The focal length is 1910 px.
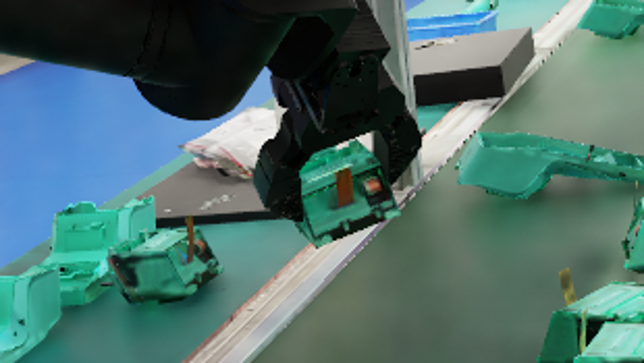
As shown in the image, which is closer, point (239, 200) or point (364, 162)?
point (364, 162)

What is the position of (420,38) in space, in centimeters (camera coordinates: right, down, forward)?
(13.7, -20.0, 266.0)

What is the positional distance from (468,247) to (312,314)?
0.203 meters

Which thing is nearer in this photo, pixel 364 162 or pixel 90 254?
pixel 364 162

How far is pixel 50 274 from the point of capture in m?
1.527

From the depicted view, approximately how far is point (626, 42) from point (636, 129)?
647 millimetres

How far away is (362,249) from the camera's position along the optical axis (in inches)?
66.30

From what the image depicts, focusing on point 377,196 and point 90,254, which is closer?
point 377,196

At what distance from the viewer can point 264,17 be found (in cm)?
113.9

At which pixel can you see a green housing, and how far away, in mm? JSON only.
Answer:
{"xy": [9, 324], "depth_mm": 1474}

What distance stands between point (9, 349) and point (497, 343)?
37.1 centimetres

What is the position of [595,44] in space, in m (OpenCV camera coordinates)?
(0.389, -0.195, 2.705)

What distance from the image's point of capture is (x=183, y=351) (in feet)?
4.649

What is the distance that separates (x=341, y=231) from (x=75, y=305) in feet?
0.859

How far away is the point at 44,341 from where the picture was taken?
1.502 m

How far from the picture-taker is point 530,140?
185.4 cm

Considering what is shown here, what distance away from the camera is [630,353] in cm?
115.3

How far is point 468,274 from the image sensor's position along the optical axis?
61.29 inches
